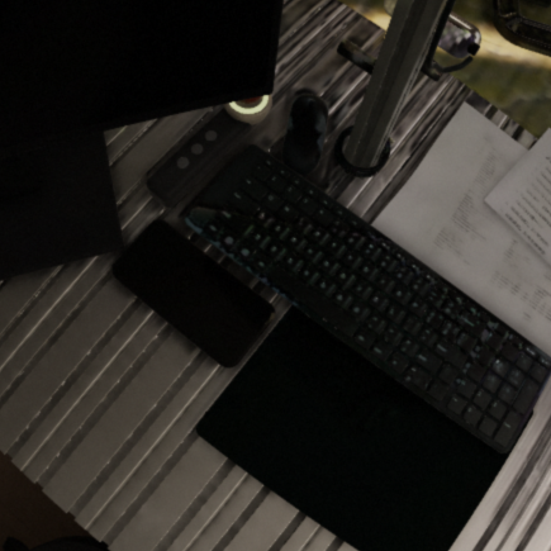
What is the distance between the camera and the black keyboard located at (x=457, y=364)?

0.519 m or so.

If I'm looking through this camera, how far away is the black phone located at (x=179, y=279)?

0.532 m or so.

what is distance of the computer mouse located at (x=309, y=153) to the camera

Close to 0.562 m.

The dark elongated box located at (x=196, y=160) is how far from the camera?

Close to 0.547 m.

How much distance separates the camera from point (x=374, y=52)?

0.636 m, roughly.

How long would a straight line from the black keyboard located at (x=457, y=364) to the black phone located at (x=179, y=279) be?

My estimate is 0.273 m.

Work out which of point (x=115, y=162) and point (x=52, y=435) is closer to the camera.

That's point (x=52, y=435).

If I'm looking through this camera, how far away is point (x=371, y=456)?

Depth: 0.503 m.

